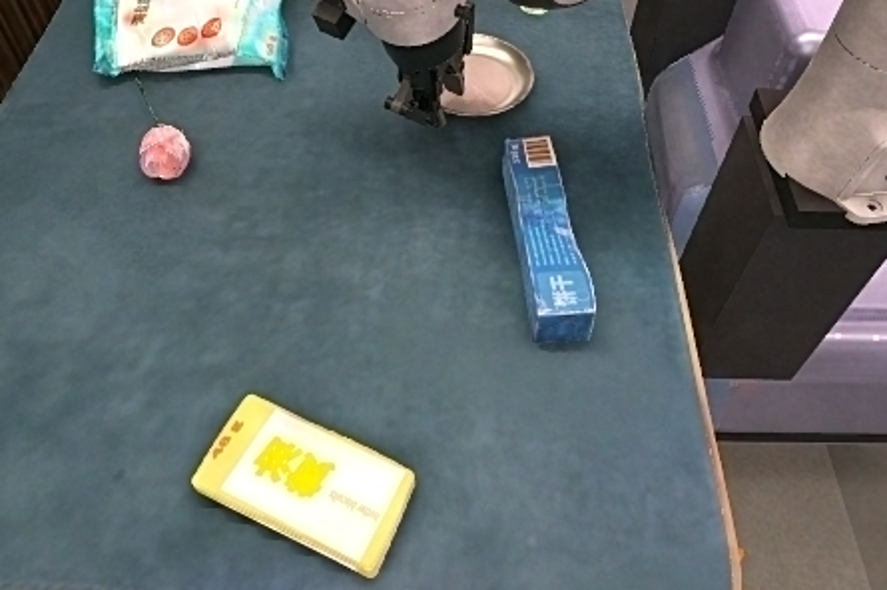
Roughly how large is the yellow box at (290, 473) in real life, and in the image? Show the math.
Actual span ≈ 15.0 cm
Edge pixels: (217, 436), (396, 527)
Apparent span = √((396 - 217)² + (527 - 436)²) = 201 px
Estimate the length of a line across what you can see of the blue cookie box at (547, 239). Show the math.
Actual span ≈ 5.1 cm
Edge pixels: (516, 245), (573, 235)
Apparent span = √((573 - 516)² + (245 - 235)²) = 58 px
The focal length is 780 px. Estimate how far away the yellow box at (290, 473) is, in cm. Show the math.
Distance from the camera = focal length · actual span / apparent span = 780 · 15.0 / 201 = 58.2 cm
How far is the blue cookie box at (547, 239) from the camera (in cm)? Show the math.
Distance from the camera = focal length · actual span / apparent span = 780 · 5.1 / 58 = 68.6 cm
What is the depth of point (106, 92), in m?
0.834
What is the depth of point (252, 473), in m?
0.564
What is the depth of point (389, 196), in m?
0.755
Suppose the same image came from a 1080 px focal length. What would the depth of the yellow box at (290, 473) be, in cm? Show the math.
Distance from the camera = focal length · actual span / apparent span = 1080 · 15.0 / 201 = 80.6 cm
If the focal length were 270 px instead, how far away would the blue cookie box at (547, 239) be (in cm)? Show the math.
Distance from the camera = focal length · actual span / apparent span = 270 · 5.1 / 58 = 23.7 cm
